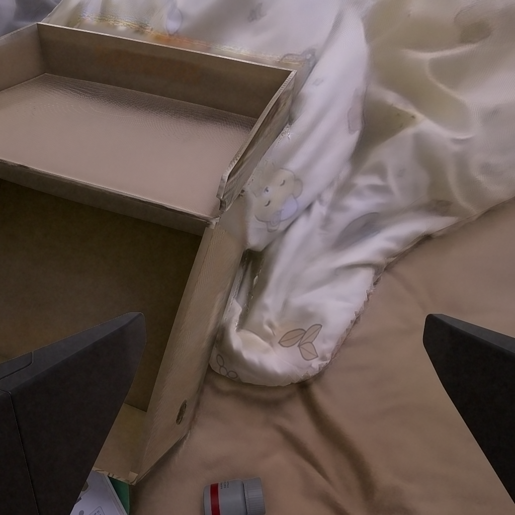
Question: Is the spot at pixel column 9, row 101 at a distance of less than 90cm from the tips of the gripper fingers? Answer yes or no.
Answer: yes

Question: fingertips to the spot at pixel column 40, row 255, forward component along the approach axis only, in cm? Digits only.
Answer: 25.5

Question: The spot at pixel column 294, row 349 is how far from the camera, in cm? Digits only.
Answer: 33.2

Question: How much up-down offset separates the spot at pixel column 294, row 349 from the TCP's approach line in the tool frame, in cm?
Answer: down 12.6

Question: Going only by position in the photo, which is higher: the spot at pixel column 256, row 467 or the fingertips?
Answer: the fingertips

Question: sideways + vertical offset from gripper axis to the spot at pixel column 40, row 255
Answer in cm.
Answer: left 23.9 / down 5.1

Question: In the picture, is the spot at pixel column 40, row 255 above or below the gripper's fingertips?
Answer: above

